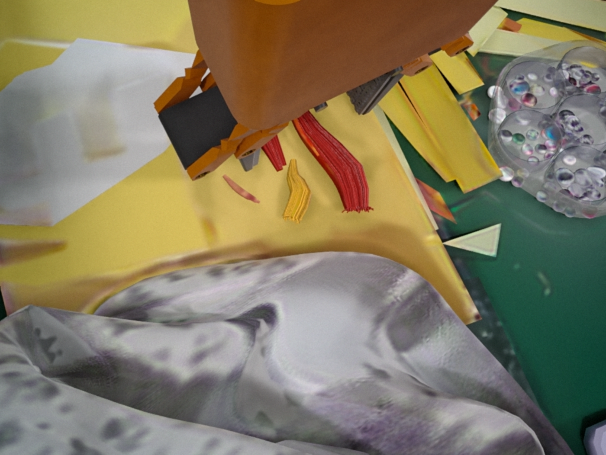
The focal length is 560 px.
the yellow strip near (474, 164) depth estimate: 29.6 centimeters
range to the red yarn tassel near (352, 184): 28.7 centimeters
camera depth of the surface at (155, 178): 30.1 centimeters
camera range to the pale paper triangle near (482, 244): 28.5 centimeters
the red yarn tassel near (352, 184)–the pale paper triangle near (482, 244) distance: 7.3 centimeters
the surface at (98, 375) camera depth: 22.6 centimeters
the surface at (15, 439) distance from viewpoint: 17.3 centimeters
